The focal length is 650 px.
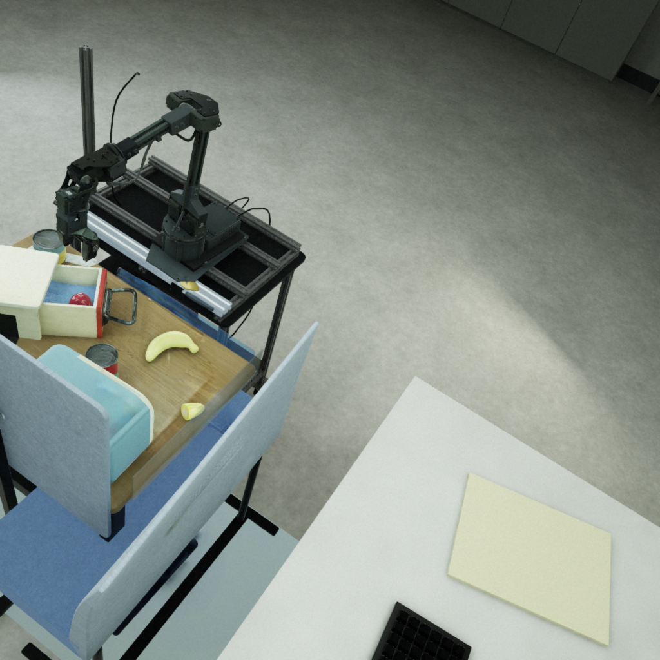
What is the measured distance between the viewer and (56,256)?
4.177 ft

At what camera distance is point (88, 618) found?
0.957 meters

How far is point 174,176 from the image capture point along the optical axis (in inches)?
67.71

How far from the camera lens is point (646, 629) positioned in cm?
108.8

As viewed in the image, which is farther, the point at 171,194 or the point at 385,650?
the point at 171,194

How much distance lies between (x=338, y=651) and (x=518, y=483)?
481mm

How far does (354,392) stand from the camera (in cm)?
221.5

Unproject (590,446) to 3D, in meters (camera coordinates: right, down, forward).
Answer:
(0.931, 0.415, 2.308)

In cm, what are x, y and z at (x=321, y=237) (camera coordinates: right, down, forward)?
(-3.7, -39.1, 273.3)

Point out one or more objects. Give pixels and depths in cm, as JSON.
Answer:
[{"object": "open drawer", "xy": [57, 325], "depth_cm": 125.0}, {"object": "yellow toy banana", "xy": [169, 337], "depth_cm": 129.8}]

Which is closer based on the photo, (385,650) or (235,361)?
(385,650)

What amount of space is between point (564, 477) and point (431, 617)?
0.420 metres

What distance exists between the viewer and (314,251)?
104.72 inches

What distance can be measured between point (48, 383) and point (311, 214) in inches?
80.10

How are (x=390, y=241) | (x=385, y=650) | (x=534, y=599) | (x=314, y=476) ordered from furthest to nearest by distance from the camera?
1. (x=390, y=241)
2. (x=314, y=476)
3. (x=534, y=599)
4. (x=385, y=650)

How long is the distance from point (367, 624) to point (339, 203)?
7.191ft

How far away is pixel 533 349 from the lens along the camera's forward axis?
101.63 inches

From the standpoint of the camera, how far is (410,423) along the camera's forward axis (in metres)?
1.261
